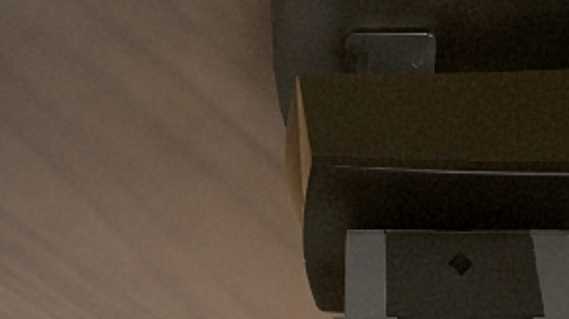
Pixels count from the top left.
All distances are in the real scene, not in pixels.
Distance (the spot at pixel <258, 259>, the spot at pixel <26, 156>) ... 5.0 centimeters
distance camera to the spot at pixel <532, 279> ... 13.0 centimeters
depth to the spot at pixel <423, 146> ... 13.9 centimeters
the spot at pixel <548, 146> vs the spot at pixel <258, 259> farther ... the spot at pixel <258, 259>
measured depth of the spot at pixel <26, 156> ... 20.7 centimeters
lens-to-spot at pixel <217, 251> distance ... 22.0 centimeters
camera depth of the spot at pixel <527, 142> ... 13.8 centimeters
